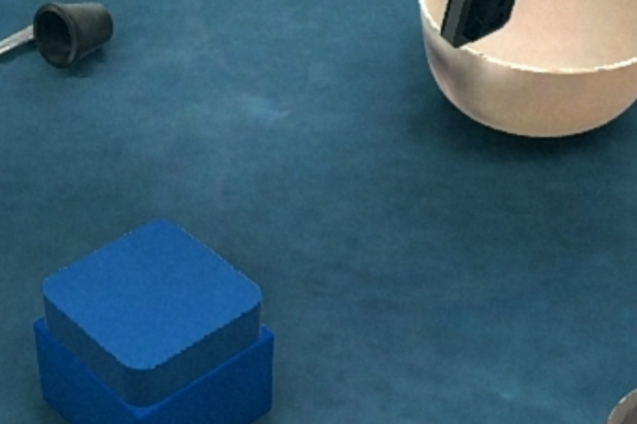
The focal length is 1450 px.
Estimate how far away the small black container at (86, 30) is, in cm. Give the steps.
Real size ~ 3.9 cm
Opposite edges: (33, 36), (112, 36)
Size in pixels = 112 - 33 = 79 px
Depth = focal length * real size / size in pixels = 1450 * 3.9 / 79 = 71.6 cm
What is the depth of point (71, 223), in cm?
62.7
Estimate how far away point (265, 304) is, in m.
0.589
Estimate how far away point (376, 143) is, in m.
0.667
